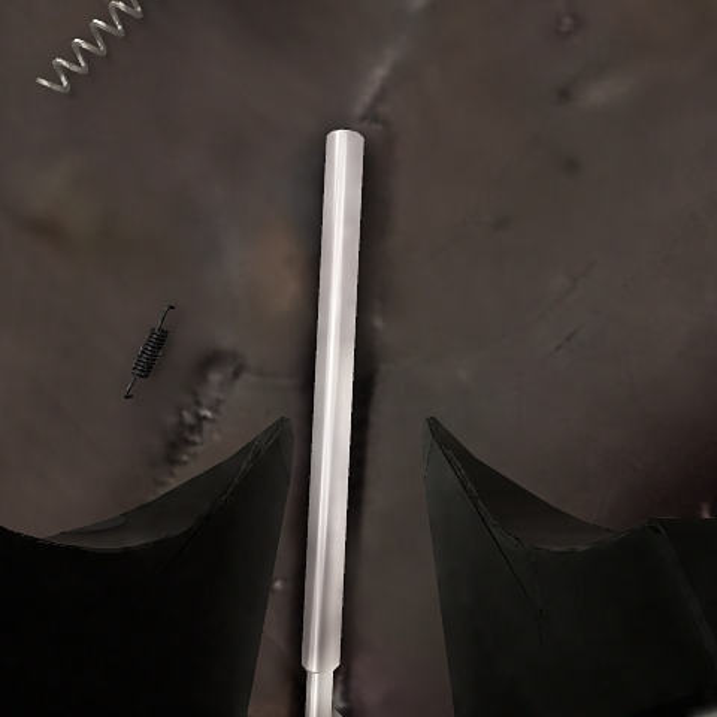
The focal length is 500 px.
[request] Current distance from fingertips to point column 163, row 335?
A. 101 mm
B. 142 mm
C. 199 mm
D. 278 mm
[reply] A
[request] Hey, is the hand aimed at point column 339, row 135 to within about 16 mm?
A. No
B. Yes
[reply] A
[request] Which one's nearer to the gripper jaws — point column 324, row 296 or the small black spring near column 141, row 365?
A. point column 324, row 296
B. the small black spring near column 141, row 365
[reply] A
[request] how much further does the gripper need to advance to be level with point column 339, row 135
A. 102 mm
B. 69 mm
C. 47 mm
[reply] A
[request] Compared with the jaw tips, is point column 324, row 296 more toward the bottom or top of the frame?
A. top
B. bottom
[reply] A
